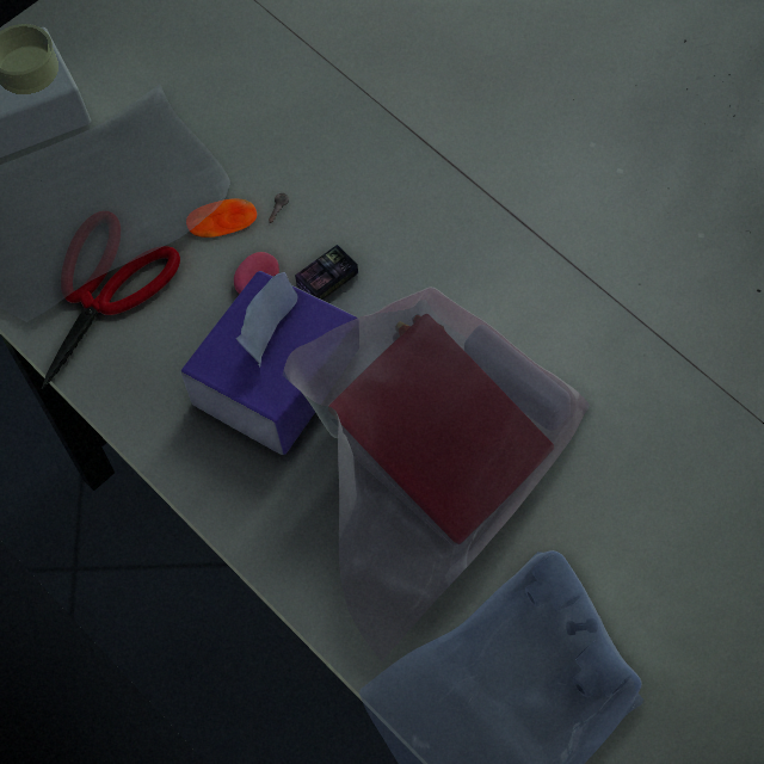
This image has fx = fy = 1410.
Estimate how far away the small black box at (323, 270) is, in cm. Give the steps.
Physical size ≈ 3.1 cm
Edge pixels: (316, 260), (337, 288)
Size in pixels = √((337 - 316)² + (288 - 260)²) = 35 px
Distance = focal length × physical size / size in pixels = 1410 × 3.1 / 35 = 124.9 cm
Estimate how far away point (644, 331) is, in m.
1.221
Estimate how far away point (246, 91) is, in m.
1.347
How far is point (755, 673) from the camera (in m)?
1.087
